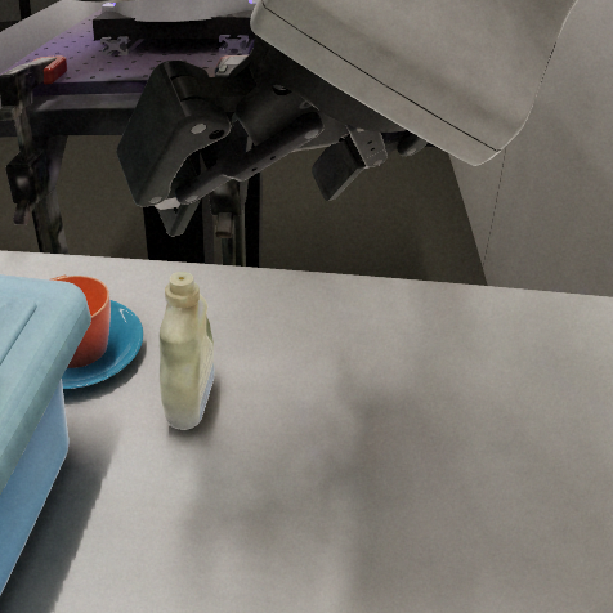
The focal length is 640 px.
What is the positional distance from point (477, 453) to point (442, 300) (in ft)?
0.511

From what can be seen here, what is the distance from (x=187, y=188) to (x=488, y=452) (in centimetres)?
24.8

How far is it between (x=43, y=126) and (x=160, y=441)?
31.3 cm

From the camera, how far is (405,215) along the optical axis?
2.131 m

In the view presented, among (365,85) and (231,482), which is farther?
(231,482)

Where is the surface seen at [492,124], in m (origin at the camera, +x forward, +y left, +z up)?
(0.129, -0.040, 0.038)

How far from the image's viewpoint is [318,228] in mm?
2034

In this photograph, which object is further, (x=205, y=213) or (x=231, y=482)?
(x=205, y=213)

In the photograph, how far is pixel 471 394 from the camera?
1.386 ft

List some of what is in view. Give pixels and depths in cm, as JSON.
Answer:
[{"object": "beige toy bottle", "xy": [192, 352], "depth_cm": 34.9}, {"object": "blue toy sink", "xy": [32, 365], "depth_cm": 27.4}]

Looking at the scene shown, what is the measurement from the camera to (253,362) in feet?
1.434

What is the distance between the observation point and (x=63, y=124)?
516 mm

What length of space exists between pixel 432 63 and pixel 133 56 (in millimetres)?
558

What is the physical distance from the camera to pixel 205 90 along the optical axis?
0.209m

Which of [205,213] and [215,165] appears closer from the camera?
[215,165]

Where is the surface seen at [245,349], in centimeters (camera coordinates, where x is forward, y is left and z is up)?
(44.7, 4.3, -3.0)

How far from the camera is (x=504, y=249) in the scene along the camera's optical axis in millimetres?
1666

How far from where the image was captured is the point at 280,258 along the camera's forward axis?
188.7 centimetres
